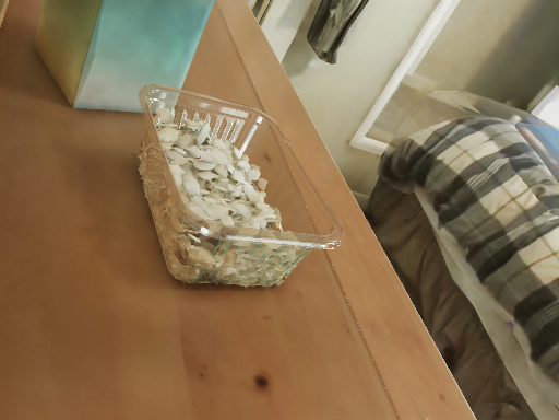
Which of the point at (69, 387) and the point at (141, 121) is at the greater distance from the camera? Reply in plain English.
The point at (141, 121) is the more distant one.

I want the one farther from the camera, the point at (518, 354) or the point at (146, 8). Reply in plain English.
It's the point at (518, 354).

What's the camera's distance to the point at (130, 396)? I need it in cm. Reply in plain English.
About 31.1 cm from the camera.

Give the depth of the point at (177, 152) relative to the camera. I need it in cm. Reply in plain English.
Maybe 45.8 cm.

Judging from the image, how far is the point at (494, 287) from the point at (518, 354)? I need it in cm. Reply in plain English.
They're about 21.3 cm apart.

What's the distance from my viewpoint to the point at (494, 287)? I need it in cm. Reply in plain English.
The point at (494, 287) sits about 170.6 cm away.

